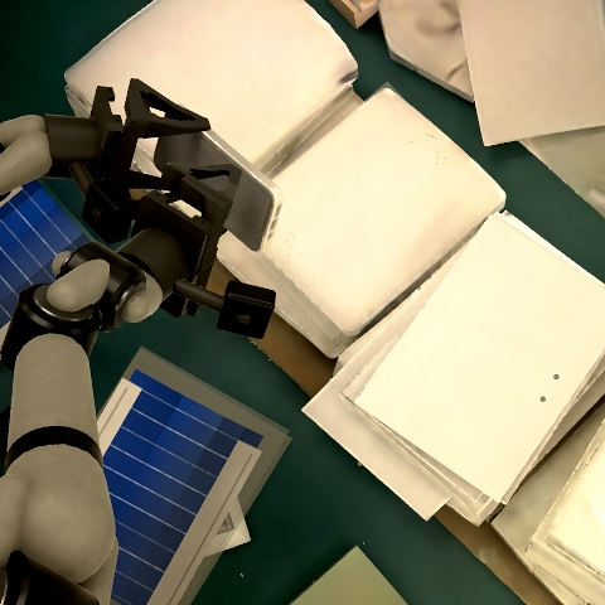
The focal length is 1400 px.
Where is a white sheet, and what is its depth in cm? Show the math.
Location: (473, 366)
Opposite edges: (426, 452), (559, 260)
Apparent size = sqrt((559 - 426)^2 + (452 - 260)^2) = 234 px
Physical size: about 23.7 cm
Depth = focal length * physical size / apparent size = 1400 * 23.7 / 234 = 141.8 cm
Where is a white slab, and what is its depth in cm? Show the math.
Location: (337, 169)
Opposite edges: (277, 279), (442, 138)
Apparent size = sqrt((442 - 277)^2 + (279 - 138)^2) = 217 px
Physical size: about 23.5 cm
Depth = focal length * physical size / apparent size = 1400 * 23.5 / 217 = 151.6 cm
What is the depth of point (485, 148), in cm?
159.2
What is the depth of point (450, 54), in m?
1.592
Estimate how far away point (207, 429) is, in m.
1.377
